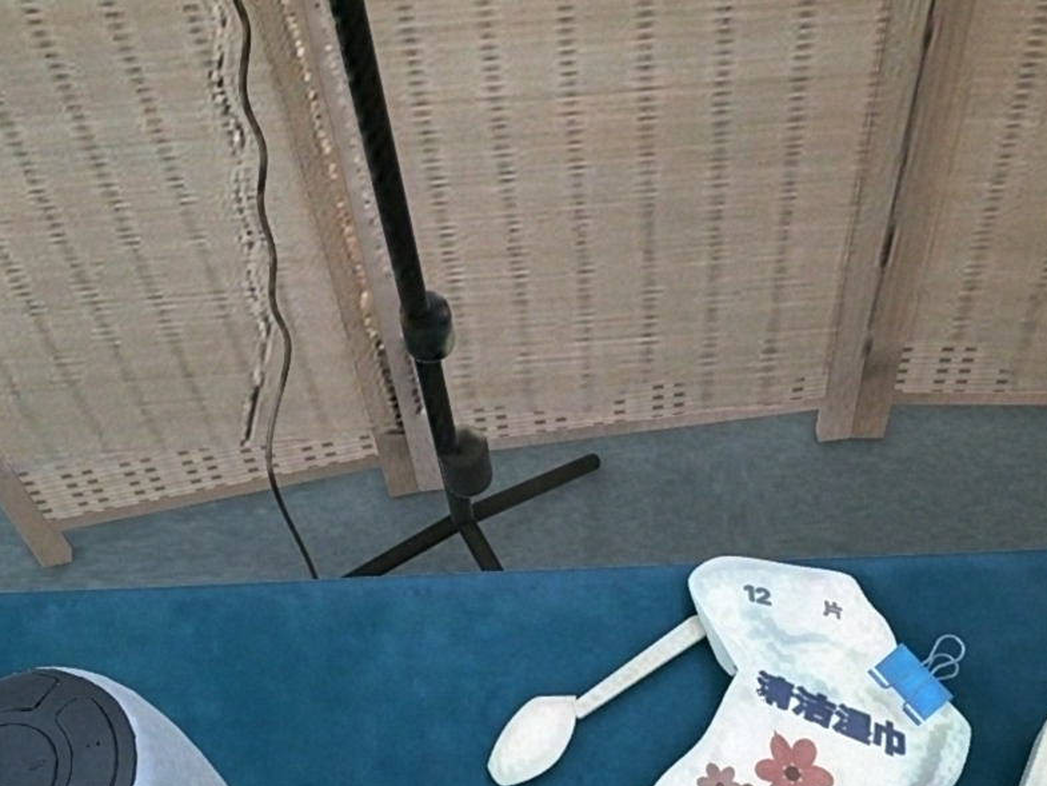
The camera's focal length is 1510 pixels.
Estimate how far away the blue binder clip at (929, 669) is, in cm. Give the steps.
Physical size ≈ 3.8 cm
Edges: (899, 695), (962, 642)
Size in pixels = √((962 − 899)² + (695 − 642)²) = 82 px
Depth = focal length × physical size ÷ size in pixels = 1510 × 3.8 ÷ 82 = 70.0 cm
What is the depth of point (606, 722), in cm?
73.2
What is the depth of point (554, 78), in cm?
118.5
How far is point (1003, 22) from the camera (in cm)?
115.7
